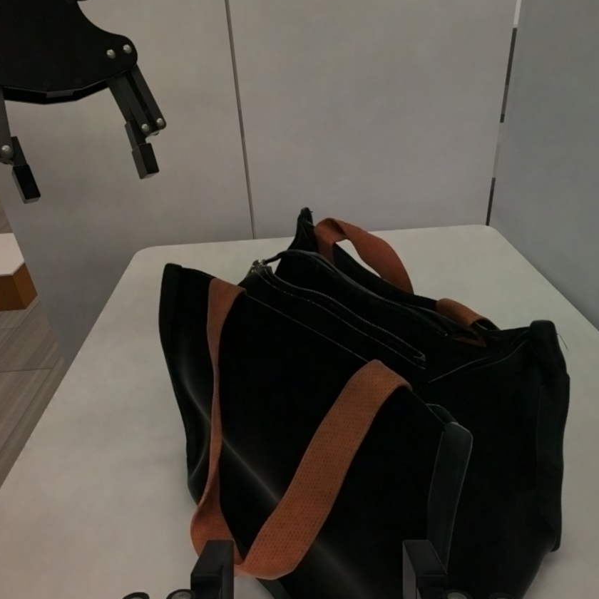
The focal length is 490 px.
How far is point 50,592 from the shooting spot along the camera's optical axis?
1.092ft

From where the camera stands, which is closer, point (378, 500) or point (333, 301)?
point (378, 500)

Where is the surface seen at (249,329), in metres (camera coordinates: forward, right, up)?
(0.286, -0.029, -0.018)

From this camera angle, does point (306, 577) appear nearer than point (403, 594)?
No

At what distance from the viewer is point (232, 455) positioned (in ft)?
1.136

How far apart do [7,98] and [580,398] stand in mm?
504

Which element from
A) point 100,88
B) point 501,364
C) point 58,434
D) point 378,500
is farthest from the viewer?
point 58,434

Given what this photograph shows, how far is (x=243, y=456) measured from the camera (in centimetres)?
29.7

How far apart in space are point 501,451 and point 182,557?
22.9 centimetres

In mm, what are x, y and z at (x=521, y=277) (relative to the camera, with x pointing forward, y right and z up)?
(651, 302, 30)

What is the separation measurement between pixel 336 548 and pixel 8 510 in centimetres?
28.9

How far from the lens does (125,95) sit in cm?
28.5

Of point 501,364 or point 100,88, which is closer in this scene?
point 501,364

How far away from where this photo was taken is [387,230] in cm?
81.1

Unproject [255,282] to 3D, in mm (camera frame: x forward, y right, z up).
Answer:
(312, -28, 11)

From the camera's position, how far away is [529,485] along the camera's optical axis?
288 millimetres

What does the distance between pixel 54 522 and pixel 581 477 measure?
0.408m

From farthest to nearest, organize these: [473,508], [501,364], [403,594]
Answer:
1. [473,508]
2. [501,364]
3. [403,594]

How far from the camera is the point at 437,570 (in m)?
0.121

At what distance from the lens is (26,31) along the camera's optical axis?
10.04 inches

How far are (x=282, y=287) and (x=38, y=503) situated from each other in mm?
274

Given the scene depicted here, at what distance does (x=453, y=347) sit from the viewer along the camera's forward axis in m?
0.278

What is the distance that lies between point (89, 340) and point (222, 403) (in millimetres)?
341
